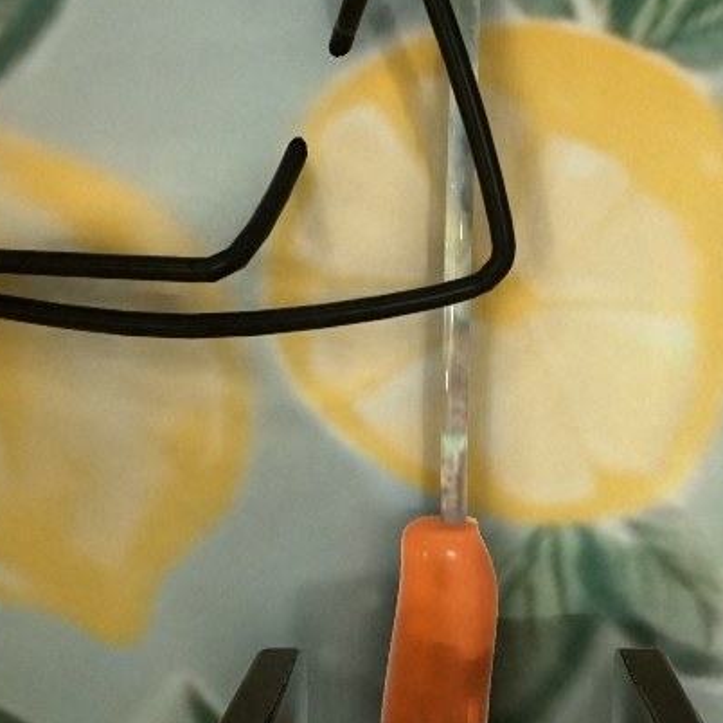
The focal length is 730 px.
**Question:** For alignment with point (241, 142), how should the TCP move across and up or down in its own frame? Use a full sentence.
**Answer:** Move the gripper 3.3 centimetres to the left and 8.4 centimetres up.

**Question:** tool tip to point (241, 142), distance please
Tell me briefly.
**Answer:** That's about 9.1 centimetres.

